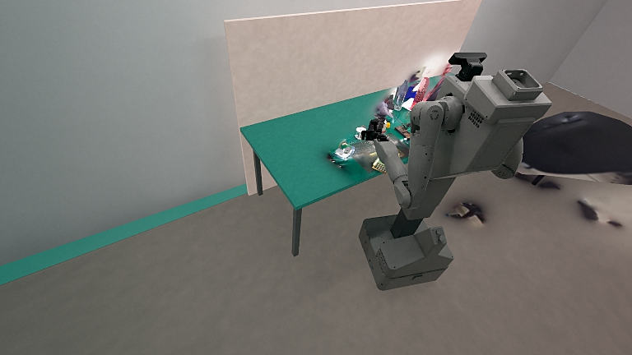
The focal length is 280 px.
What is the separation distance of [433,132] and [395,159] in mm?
317

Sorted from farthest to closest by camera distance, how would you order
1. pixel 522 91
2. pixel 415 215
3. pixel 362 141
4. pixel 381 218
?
pixel 381 218
pixel 362 141
pixel 415 215
pixel 522 91

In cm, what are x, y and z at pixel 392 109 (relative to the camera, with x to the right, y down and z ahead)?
(64.2, -56.6, 229.6)

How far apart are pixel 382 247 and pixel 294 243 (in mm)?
628

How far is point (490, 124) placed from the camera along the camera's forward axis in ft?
3.559

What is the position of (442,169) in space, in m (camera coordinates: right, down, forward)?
(0.640, -0.040, 1.396)

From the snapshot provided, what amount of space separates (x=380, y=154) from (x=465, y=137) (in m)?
0.489

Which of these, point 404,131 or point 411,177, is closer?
point 411,177

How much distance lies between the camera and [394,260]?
1.785 meters

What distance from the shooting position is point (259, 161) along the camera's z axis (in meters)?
2.266

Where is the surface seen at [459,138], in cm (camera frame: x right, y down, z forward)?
(65.6, -17.8, 125.7)

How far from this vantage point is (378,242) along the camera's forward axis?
2020mm

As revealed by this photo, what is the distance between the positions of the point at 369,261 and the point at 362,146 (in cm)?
86.9

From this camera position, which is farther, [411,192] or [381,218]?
[381,218]

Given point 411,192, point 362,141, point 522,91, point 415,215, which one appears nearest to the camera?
point 522,91

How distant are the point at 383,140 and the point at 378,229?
2.513ft

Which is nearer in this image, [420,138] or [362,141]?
[420,138]

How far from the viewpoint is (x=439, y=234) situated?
161.7cm

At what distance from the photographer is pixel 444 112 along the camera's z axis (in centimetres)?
125.5

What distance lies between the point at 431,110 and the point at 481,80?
0.212 meters

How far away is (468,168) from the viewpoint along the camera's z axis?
1.228 metres

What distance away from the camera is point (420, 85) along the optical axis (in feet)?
7.266

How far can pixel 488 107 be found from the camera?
104.2 cm
